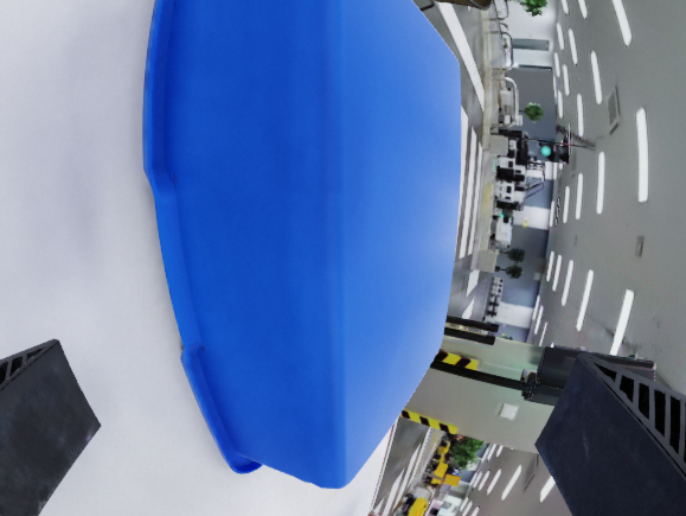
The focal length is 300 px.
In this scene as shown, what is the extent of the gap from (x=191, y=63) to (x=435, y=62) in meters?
0.134

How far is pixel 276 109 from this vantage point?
0.276 ft

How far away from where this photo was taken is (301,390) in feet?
0.381

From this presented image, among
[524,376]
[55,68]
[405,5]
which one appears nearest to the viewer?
[55,68]

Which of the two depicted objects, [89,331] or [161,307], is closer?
[89,331]

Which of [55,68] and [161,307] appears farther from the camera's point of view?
[161,307]

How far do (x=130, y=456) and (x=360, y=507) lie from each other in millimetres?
557

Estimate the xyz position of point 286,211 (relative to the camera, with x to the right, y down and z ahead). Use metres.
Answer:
(-0.018, -0.014, 0.093)

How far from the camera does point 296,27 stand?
0.239 ft

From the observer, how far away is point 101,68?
0.075 meters

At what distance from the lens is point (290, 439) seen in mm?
133

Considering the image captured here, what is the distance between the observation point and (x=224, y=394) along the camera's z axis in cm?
14.2

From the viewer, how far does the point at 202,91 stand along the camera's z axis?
9.3 centimetres

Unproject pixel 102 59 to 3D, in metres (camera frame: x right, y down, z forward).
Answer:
(-0.094, -0.077, 0.074)

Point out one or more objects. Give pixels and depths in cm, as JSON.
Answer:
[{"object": "blue bin", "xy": [289, 69], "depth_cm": 7.8}]

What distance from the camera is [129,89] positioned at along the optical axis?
0.089 m

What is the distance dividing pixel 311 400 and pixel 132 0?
0.188 meters

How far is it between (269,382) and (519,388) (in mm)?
1553
